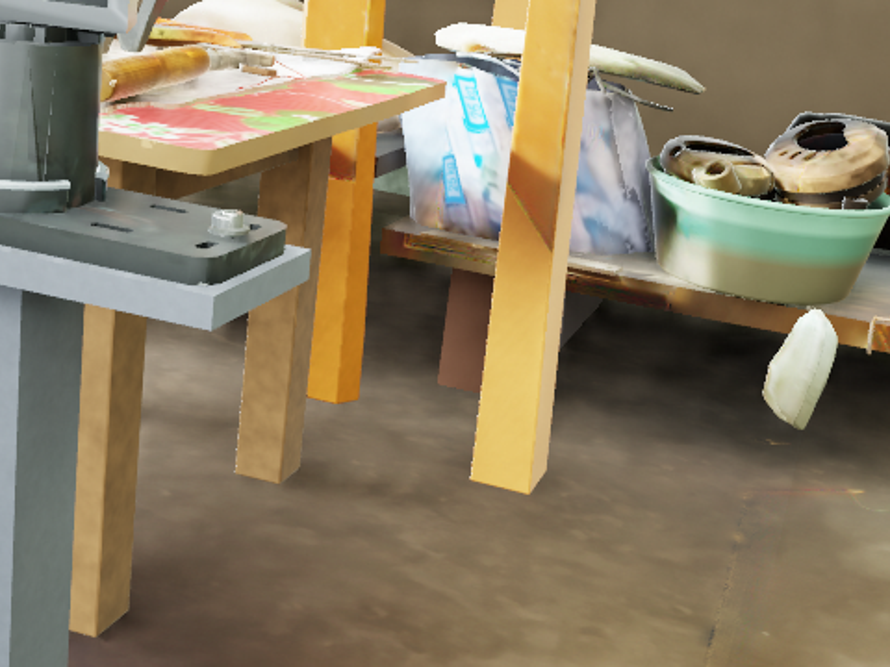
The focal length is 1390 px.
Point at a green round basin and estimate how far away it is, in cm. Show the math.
Pixel: (703, 239)
Edge pixels: (652, 219), (869, 254)
Size in the image = sqrt((869 - 652)^2 + (254 - 219)^2) = 220 px
Actual size: about 19.6 cm
Depth = focal length * actual size / size in the image = 1390 * 19.6 / 220 = 123.8 cm
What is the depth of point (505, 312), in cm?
111.6
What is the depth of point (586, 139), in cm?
128.5
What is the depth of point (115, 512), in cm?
84.7
